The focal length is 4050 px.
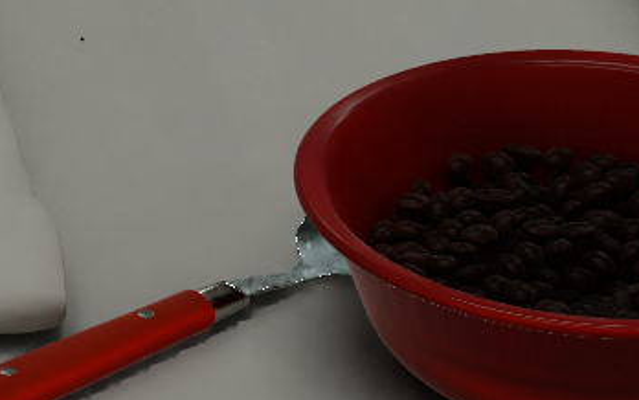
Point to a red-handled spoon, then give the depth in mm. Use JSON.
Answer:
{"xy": [318, 259], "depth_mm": 1166}

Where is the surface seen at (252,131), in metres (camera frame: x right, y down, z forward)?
(-0.020, -0.021, 1.239)

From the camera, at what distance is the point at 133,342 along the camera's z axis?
110.6 cm

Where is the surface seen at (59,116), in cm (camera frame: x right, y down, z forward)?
(-8.0, -2.6, 124.2)

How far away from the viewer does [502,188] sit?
1157 millimetres

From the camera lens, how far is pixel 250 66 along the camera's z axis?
4.192 feet

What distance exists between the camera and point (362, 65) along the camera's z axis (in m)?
1.283

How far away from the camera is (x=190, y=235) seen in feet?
3.871

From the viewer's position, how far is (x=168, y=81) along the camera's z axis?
1.266m

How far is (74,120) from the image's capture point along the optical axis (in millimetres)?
1240

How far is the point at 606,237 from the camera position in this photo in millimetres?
1145
